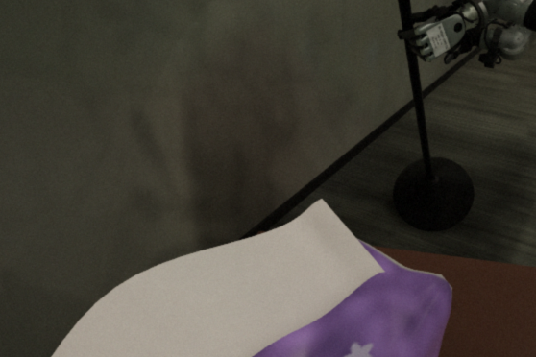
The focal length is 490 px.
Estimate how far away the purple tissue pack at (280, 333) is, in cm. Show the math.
Physical span ≈ 14.5 cm
Opposite edges: (68, 333), (443, 333)
Apparent span = 443 − 68 = 375 px
Depth = focal length × physical span / apparent span = 490 × 14.5 / 375 = 18.9 cm
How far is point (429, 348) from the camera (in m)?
0.21
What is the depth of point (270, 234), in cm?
19.7
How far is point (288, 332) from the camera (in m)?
0.19
